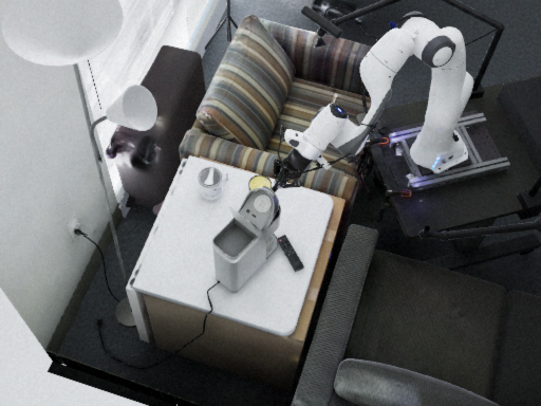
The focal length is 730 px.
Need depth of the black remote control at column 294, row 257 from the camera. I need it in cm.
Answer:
269
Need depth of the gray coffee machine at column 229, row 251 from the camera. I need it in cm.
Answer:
242
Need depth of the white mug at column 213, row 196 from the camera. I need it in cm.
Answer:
278
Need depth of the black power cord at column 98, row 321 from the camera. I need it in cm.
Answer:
324
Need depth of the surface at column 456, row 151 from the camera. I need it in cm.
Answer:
276
